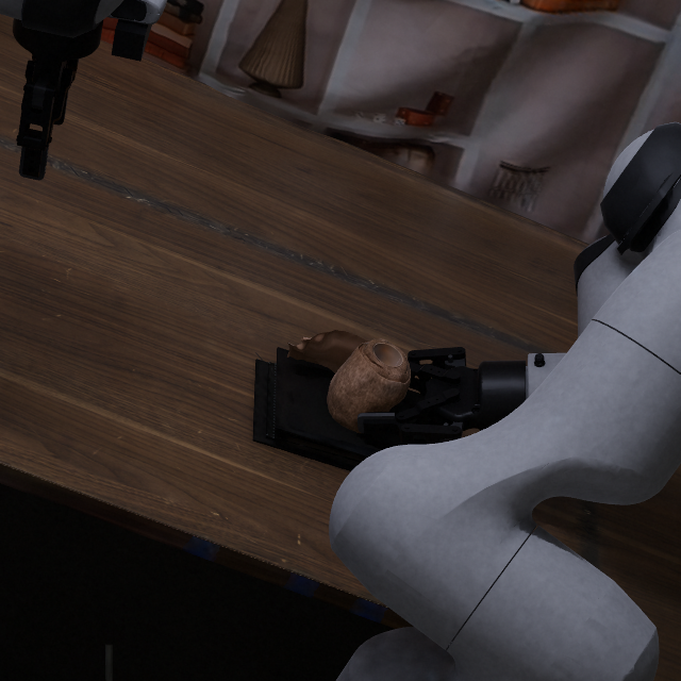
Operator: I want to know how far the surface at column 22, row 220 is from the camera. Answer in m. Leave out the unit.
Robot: 1.97
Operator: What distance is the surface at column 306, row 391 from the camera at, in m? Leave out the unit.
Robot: 1.92
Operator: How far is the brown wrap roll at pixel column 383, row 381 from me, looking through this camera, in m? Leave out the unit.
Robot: 1.87
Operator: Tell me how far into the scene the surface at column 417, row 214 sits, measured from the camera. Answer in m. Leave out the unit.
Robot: 2.30
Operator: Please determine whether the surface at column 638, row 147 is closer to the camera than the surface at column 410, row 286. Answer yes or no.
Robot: Yes
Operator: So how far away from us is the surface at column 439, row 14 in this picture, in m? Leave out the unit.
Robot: 2.25
